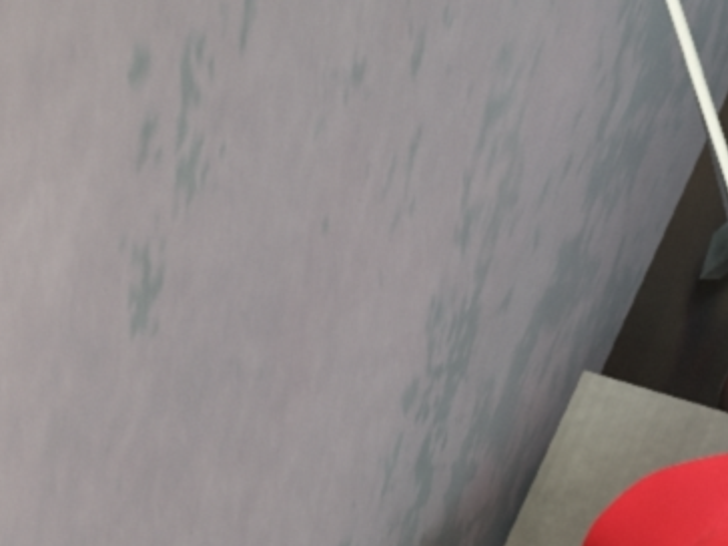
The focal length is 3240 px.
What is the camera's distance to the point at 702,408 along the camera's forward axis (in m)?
2.30

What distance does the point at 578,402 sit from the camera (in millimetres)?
2308

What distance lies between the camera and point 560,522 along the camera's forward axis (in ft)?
7.36

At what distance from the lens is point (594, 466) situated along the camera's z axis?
2273 millimetres
